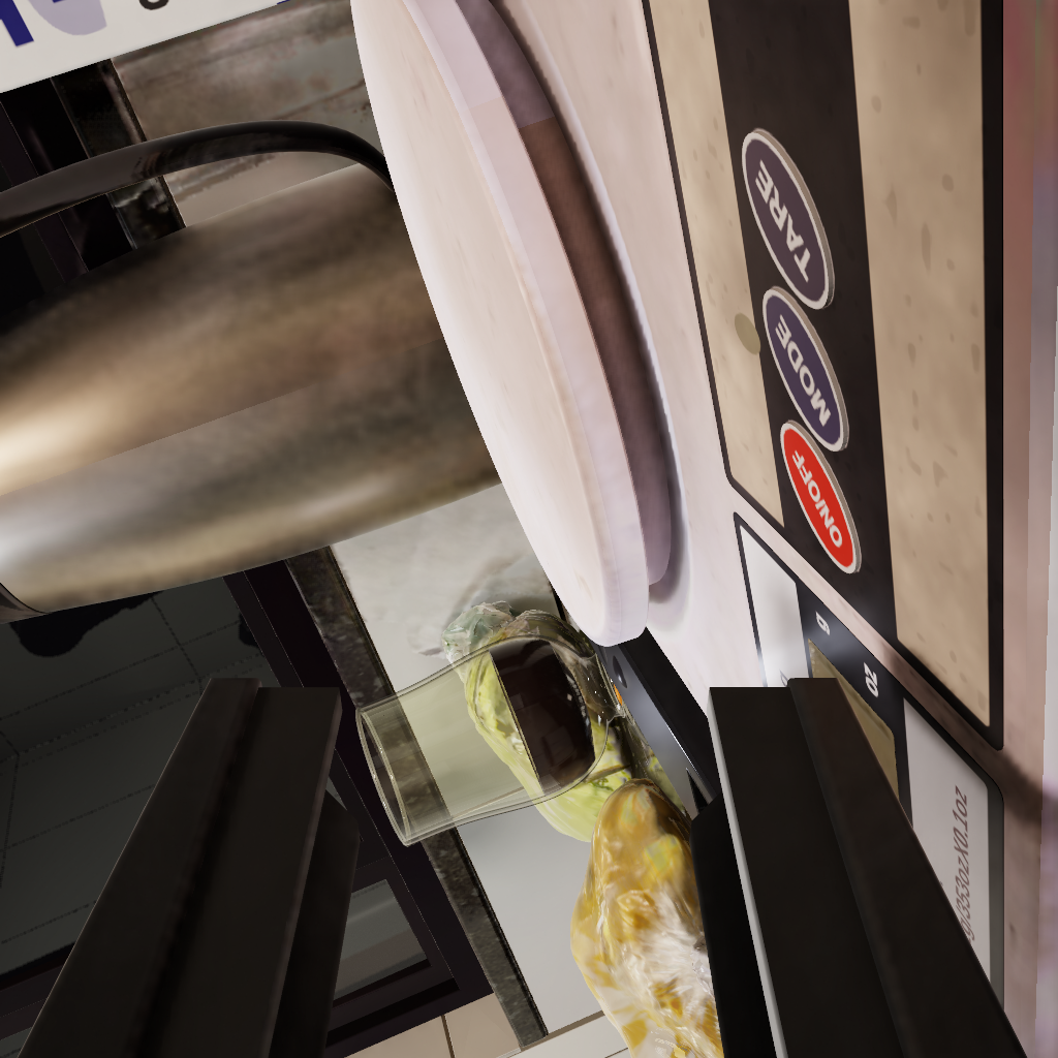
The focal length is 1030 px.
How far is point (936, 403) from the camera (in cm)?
8.2
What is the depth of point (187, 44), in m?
0.410
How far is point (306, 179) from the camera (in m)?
0.447
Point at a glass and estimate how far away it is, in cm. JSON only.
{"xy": [448, 764], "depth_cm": 41.4}
